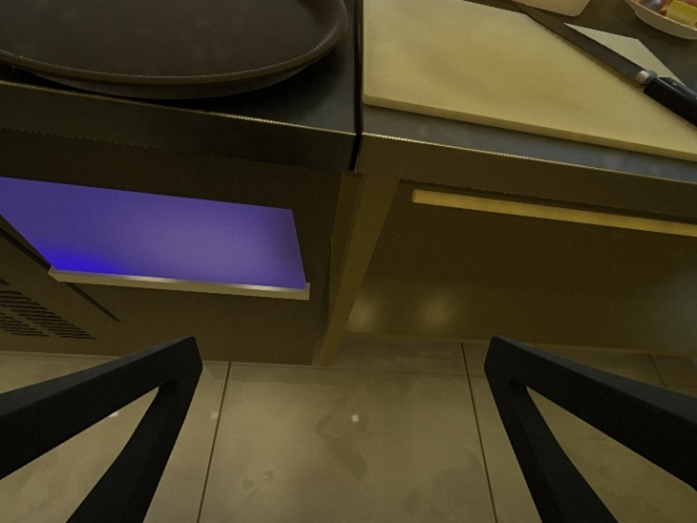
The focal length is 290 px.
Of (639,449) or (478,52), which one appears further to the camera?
(478,52)

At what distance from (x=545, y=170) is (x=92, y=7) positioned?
0.45 meters

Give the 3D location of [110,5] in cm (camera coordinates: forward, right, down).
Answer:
(31.3, -22.6, -23.2)

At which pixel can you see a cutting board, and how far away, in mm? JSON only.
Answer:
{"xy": [467, 53], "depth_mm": 375}

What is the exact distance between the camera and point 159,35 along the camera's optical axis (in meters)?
0.29

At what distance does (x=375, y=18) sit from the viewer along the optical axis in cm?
39.1

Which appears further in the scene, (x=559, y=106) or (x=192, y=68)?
(x=559, y=106)

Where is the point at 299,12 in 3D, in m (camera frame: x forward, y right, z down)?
(0.374, -0.057, -0.267)

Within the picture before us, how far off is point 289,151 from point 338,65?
0.12 meters

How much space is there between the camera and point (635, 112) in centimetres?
35.7

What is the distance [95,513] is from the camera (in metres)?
0.06

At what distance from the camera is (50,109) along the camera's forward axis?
0.24m

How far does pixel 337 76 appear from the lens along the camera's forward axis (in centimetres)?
31.3

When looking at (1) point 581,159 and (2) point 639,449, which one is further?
(1) point 581,159

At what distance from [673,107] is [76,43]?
1.974ft

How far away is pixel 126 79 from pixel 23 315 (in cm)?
66.4

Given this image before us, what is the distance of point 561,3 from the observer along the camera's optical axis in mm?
546

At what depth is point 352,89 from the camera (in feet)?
0.99
